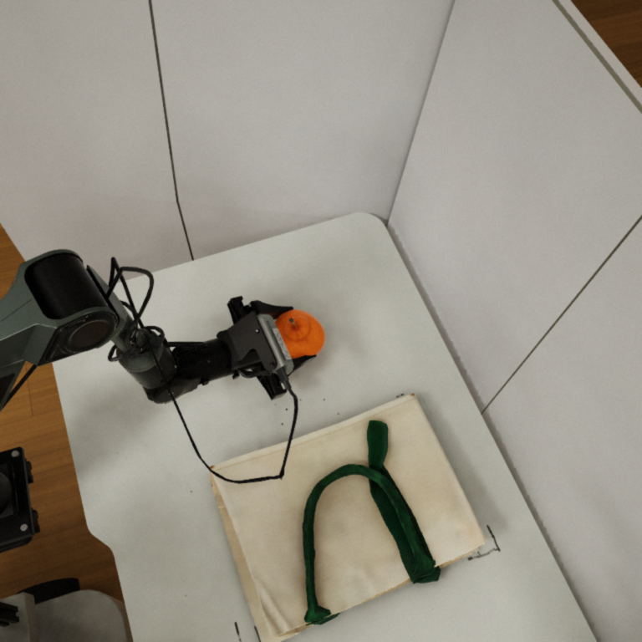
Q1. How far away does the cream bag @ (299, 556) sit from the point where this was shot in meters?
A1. 0.922

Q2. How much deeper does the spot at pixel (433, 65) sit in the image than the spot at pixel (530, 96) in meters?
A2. 0.178

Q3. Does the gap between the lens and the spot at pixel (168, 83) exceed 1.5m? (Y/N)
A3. N.

